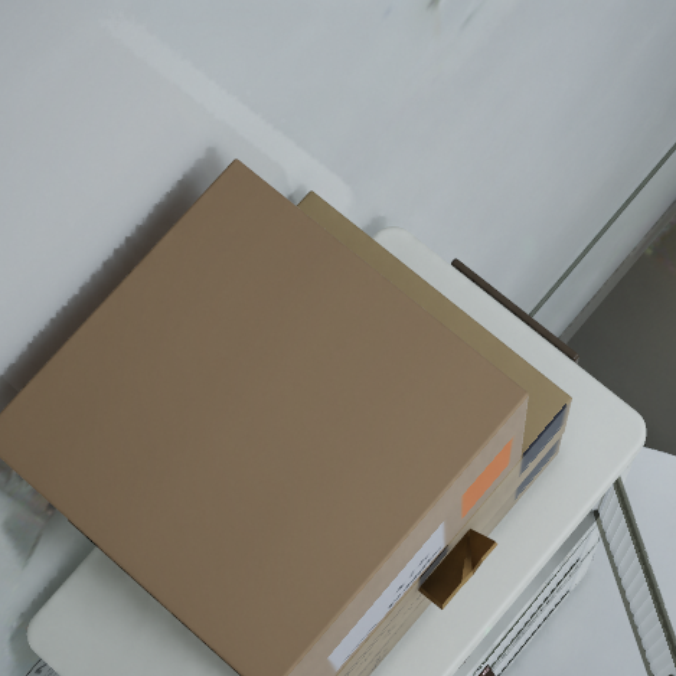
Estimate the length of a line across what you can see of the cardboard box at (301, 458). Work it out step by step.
Real size: about 27.4 cm
Edges: (113, 289), (425, 570)
Apparent size = sqrt((425 - 113)^2 + (570 - 289)^2) = 420 px
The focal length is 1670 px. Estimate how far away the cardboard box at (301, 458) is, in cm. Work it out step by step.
Depth = focal length * real size / apparent size = 1670 * 27.4 / 420 = 108.9 cm
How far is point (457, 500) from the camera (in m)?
1.058
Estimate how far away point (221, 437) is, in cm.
100.7
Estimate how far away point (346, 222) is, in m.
1.241
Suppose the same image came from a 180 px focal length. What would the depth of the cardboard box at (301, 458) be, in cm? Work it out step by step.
Depth = focal length * real size / apparent size = 180 * 27.4 / 420 = 11.7 cm
